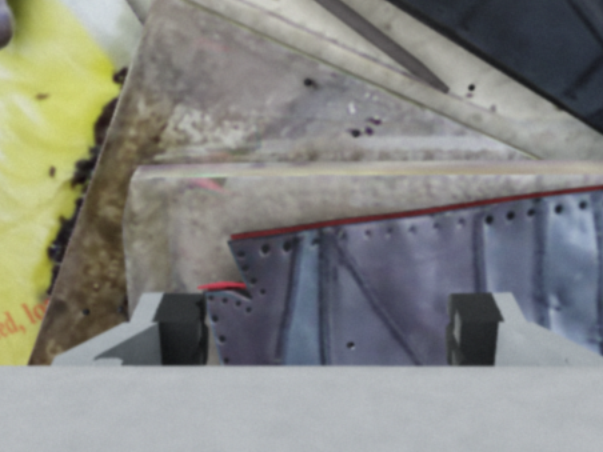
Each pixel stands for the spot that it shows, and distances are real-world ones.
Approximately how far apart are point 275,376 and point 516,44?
231mm

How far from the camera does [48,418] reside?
12.5 centimetres

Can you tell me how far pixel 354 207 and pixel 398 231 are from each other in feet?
0.082

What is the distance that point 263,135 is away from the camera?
1.168 feet

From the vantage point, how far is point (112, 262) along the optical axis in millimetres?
379

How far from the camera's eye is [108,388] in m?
0.132

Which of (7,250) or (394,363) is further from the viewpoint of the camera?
(7,250)

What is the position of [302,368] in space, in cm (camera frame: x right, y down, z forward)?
(0.0, 2.5, 13.9)

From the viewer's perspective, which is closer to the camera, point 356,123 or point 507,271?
point 507,271

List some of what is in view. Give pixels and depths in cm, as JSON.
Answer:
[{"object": "flat rectangular slab", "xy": [274, 86], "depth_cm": 34.7}, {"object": "dark metal punch", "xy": [423, 74], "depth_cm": 35.6}]

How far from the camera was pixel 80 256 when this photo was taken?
378 millimetres

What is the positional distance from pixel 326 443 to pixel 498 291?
23.1 cm

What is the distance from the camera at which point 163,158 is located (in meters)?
0.360

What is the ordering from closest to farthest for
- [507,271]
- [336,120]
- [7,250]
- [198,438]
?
[198,438], [507,271], [336,120], [7,250]

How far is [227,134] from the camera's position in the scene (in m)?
0.356

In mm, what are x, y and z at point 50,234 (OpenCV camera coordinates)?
(-122, 4, 386)

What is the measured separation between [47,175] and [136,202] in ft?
0.190

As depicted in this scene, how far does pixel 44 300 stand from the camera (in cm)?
40.2
